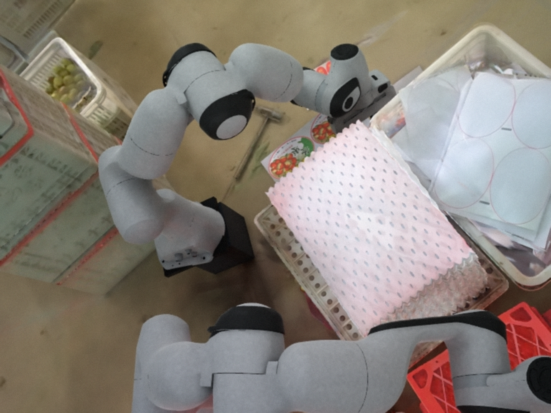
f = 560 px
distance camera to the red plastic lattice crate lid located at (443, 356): 115 centimeters
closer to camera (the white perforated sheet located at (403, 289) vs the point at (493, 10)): the white perforated sheet located at (403, 289)
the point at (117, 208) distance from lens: 122 centimeters
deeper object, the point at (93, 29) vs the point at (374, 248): the point at (93, 29)
